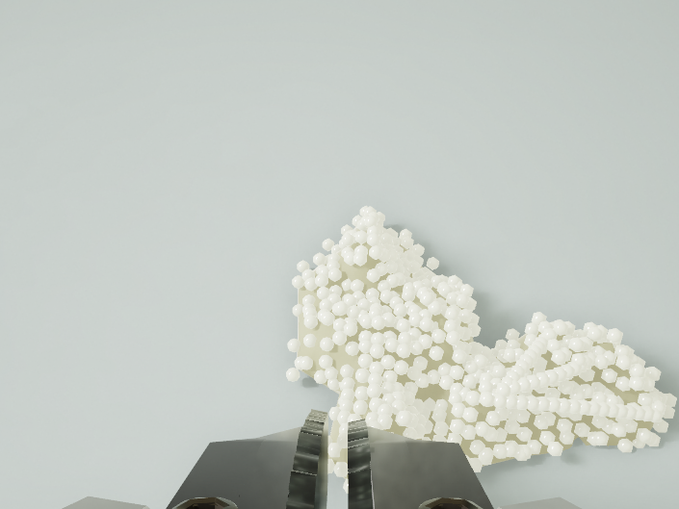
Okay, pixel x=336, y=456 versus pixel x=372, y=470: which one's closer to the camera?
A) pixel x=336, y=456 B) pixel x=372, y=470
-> B) pixel x=372, y=470
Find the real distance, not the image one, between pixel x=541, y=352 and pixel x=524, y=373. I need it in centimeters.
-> 0.6 cm
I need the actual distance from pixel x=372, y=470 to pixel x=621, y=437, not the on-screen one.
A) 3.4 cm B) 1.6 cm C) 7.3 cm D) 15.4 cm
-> C) 7.3 cm
